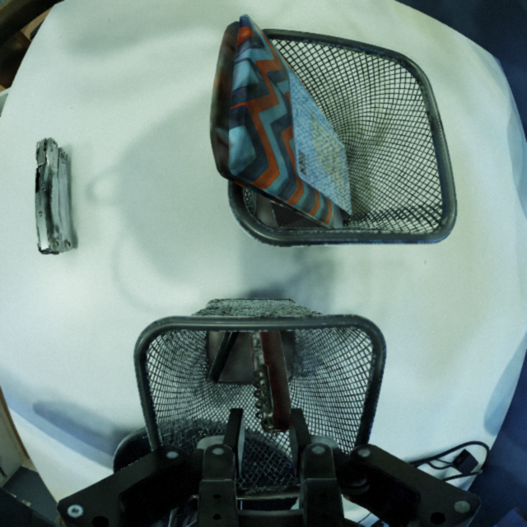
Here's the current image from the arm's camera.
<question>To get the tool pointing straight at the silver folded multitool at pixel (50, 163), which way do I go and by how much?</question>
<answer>17.1 centimetres to the left, 17.1 centimetres up.</answer>
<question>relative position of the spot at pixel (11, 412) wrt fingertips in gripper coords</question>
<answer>31.4 centimetres to the left, 9.2 centimetres down, 4.7 centimetres forward.</answer>
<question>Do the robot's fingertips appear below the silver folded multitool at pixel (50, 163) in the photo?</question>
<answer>Yes.</answer>
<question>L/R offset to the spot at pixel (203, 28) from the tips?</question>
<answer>6.2 centimetres to the left.</answer>
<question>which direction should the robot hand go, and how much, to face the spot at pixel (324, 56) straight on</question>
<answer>5.7 centimetres to the right, 29.6 centimetres up.</answer>
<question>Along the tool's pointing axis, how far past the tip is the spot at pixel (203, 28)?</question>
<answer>3.8 centimetres.</answer>
